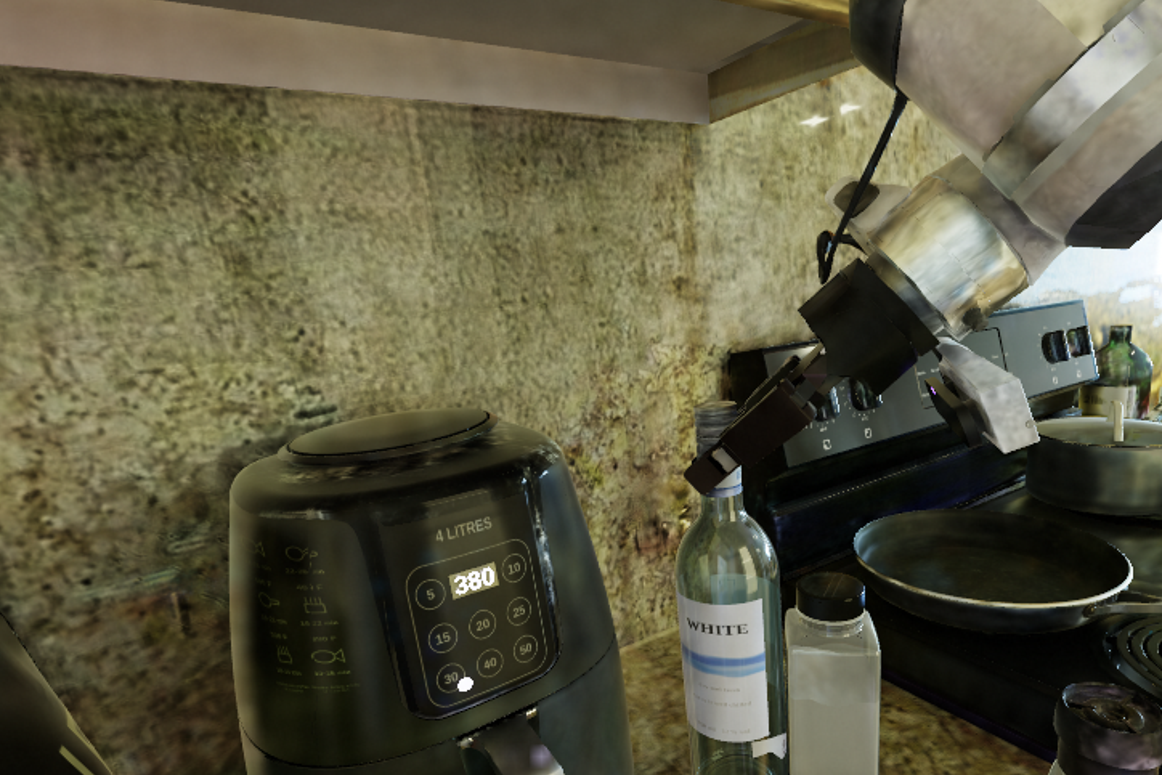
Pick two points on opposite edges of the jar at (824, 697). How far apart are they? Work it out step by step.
Actual size ≈ 7.3 cm
Opposite edges: (786, 697), (880, 697)
Size in pixels = 880 - 786 = 94 px
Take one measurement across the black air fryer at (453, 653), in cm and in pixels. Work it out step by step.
Actual size ≈ 23.3 cm
Opposite edges: (236, 697), (612, 622)
Size in pixels = √((612 - 236)² + (697 - 622)²) = 383 px
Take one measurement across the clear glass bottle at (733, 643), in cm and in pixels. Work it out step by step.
Actual size ≈ 7.3 cm
Opposite edges: (680, 646), (783, 641)
Size in pixels = √((783 - 680)² + (646 - 641)²) = 103 px
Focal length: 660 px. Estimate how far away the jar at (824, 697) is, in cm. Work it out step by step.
Distance = focal length · actual size / size in pixels = 660 · 7.3 / 94 = 51.3 cm
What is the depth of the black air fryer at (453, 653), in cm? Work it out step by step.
Distance = focal length · actual size / size in pixels = 660 · 23.3 / 383 = 40.2 cm
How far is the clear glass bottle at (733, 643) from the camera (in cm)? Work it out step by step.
Distance = focal length · actual size / size in pixels = 660 · 7.3 / 103 = 46.8 cm
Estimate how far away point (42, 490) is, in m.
0.477
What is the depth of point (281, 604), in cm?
36.3
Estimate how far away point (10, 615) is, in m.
0.479
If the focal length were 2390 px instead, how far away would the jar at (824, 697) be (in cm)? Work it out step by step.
Distance = focal length · actual size / size in pixels = 2390 · 7.3 / 94 = 185.6 cm
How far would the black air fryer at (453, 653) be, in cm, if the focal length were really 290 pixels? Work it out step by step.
Distance = focal length · actual size / size in pixels = 290 · 23.3 / 383 = 17.6 cm
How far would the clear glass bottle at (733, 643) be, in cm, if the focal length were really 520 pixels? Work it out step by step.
Distance = focal length · actual size / size in pixels = 520 · 7.3 / 103 = 36.9 cm
